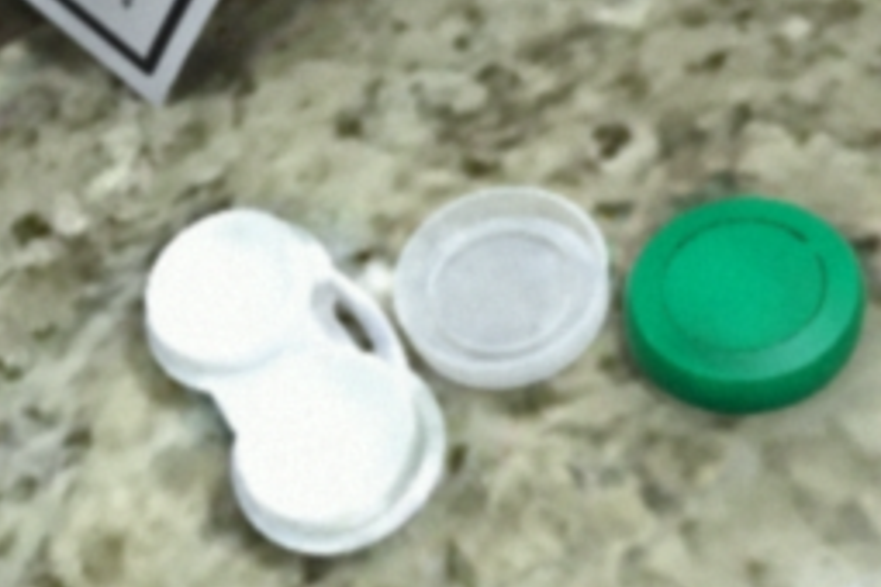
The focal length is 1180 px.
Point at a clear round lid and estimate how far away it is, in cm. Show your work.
Pixel: (526, 253)
Edges: (393, 288), (607, 288)
Apparent size = 607 - 393 = 214 px
Real size ≈ 3.2 cm
Distance = focal length × real size / apparent size = 1180 × 3.2 / 214 = 17.6 cm
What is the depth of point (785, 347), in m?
0.156
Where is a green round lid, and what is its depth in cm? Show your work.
Pixel: (758, 319)
Edges: (621, 305), (867, 305)
Apparent size = 867 - 621 = 246 px
Real size ≈ 3.2 cm
Distance = focal length × real size / apparent size = 1180 × 3.2 / 246 = 15.3 cm
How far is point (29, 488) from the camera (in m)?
0.189
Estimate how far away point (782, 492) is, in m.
0.156
